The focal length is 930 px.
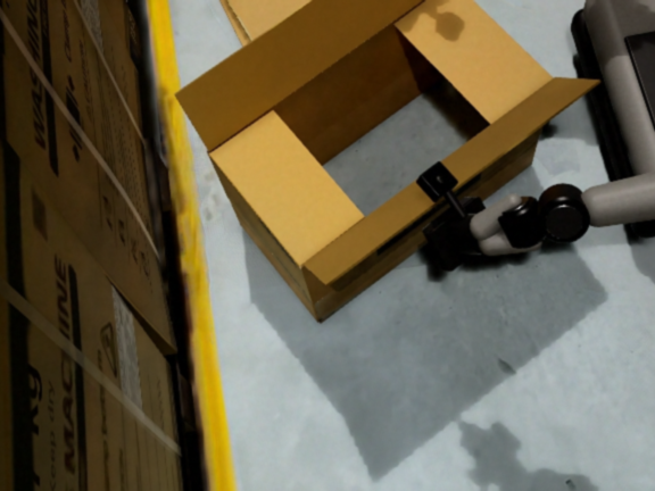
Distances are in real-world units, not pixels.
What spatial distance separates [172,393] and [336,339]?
1.127ft

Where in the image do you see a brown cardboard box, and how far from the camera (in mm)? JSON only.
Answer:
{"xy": [331, 97], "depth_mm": 1702}

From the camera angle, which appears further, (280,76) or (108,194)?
(280,76)

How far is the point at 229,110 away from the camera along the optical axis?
5.078ft

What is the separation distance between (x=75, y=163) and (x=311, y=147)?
0.692m

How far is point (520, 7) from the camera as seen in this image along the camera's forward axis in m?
2.002

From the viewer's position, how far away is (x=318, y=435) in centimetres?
171.0

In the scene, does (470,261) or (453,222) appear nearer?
(453,222)

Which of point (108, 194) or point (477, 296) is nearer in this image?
point (108, 194)

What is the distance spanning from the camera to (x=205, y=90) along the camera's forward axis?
59.12 inches

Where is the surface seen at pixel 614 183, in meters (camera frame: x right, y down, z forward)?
(0.361, -0.078, 1.179)

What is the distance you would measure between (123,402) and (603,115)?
1.087 meters

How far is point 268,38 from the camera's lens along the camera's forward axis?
59.58 inches

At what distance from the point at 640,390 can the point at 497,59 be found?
649 millimetres

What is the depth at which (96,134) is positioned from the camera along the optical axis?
1320 millimetres

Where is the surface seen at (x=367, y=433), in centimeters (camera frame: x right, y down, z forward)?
(7.4, 34.5, 170.5)

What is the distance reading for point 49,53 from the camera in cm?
115.4

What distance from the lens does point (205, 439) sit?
1725mm
